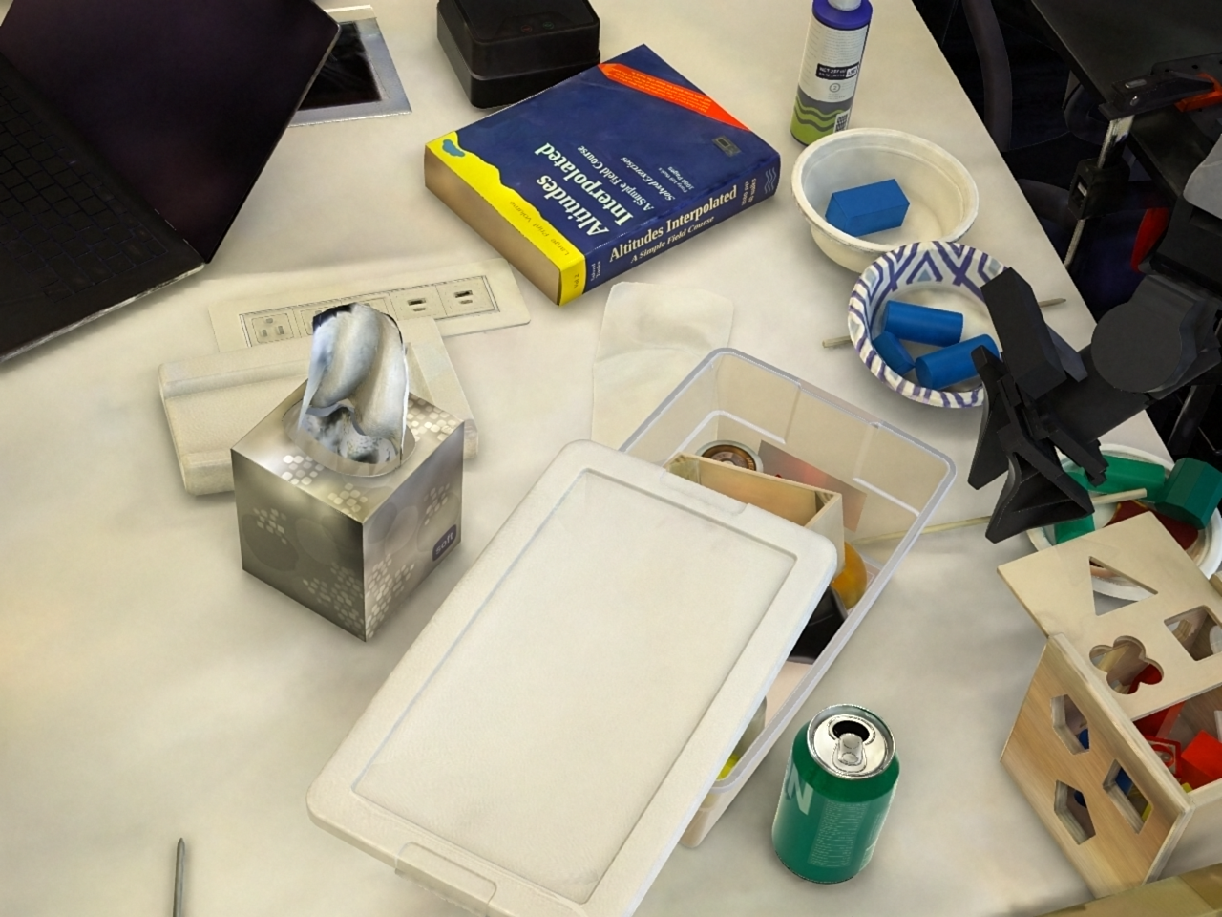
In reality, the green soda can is 0.2 feet wide.
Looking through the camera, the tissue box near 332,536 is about 4.3 feet away.
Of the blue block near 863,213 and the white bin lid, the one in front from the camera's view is the white bin lid.
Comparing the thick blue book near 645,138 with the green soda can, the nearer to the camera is the green soda can.
